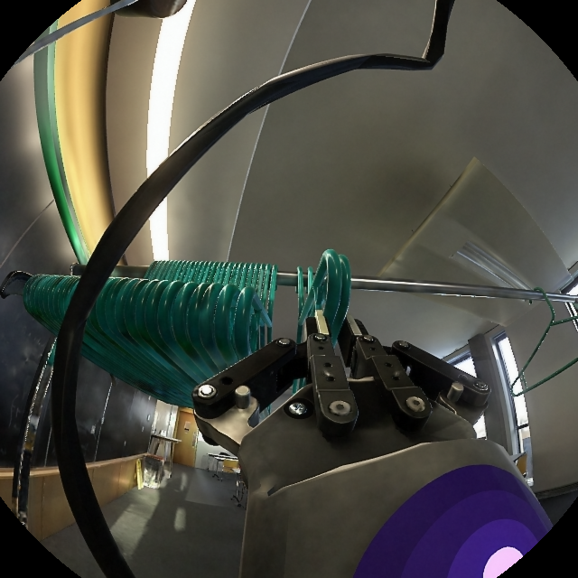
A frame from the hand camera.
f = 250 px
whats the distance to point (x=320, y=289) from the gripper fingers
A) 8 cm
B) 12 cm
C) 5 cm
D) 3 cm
D
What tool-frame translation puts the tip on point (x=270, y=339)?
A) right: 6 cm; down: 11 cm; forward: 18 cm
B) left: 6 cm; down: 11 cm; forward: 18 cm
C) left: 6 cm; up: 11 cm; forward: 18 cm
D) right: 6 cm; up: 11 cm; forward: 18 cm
B
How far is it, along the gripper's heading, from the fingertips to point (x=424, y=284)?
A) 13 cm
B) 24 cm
B
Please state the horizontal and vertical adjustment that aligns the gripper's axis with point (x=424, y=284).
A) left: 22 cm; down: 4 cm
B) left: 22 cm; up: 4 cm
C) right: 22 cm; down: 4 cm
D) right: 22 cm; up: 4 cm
C
